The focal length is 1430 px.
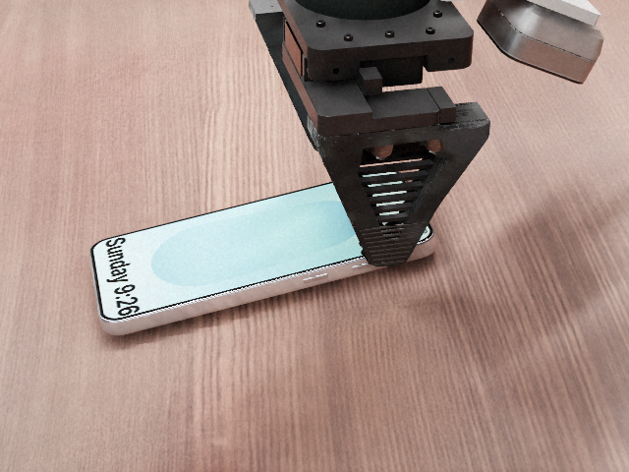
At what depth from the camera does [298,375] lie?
0.562 meters

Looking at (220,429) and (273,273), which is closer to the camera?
(220,429)

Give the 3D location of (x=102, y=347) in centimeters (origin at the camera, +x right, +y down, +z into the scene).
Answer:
(-8.8, 4.6, 59.6)

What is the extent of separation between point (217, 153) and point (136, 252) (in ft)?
0.320

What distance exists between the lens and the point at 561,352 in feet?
1.800

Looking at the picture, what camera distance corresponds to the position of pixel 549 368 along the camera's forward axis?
1.779ft

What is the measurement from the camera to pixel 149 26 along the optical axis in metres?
0.855

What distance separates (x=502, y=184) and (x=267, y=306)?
128mm

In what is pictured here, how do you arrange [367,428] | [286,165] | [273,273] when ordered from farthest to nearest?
[286,165], [273,273], [367,428]

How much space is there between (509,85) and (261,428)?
0.269 m

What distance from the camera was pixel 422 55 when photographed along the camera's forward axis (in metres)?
0.541

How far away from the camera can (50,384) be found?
1.905 feet

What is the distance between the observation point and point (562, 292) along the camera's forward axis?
1.901ft

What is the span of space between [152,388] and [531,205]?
189 millimetres

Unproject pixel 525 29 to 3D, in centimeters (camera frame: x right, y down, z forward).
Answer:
(8.4, -8.2, 57.1)

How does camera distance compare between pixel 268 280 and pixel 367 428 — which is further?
pixel 268 280

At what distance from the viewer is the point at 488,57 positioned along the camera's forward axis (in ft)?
2.482

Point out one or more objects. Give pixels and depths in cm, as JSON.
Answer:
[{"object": "phone", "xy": [324, 245], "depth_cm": 61.6}]
